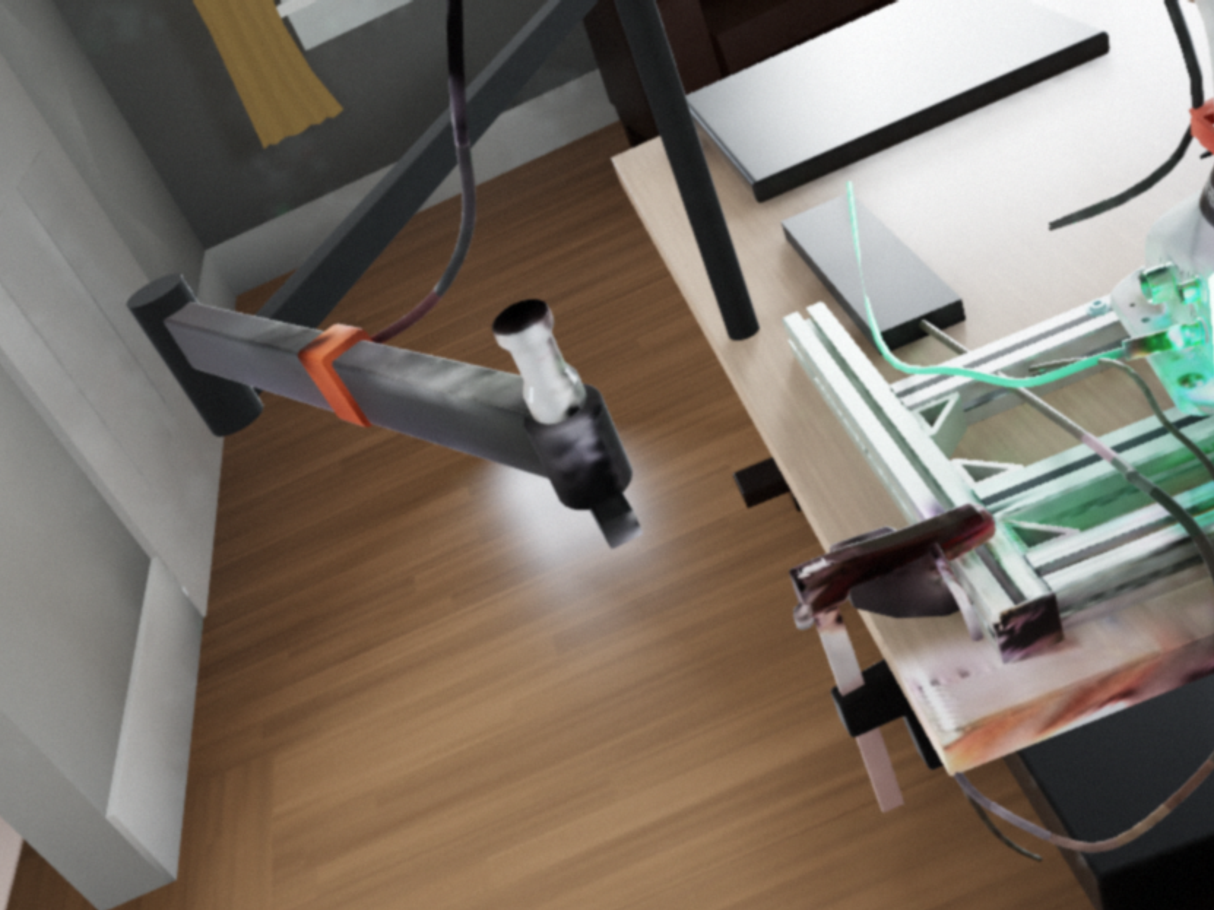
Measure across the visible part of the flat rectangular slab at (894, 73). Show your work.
True size ≈ 40.4 cm
Opposite edges: (715, 151), (1049, 7)
Size in the image = √((1049 − 715)² + (151 − 7)²) = 364 px
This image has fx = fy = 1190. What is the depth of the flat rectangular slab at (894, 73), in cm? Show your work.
Distance = focal length × true size ÷ size in the image = 1190 × 40.4 ÷ 364 = 132.1 cm
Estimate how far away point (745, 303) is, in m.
1.075
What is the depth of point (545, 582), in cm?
212.5
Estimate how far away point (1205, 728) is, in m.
1.204
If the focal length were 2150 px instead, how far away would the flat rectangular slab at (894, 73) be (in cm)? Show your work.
Distance = focal length × true size ÷ size in the image = 2150 × 40.4 ÷ 364 = 238.6 cm
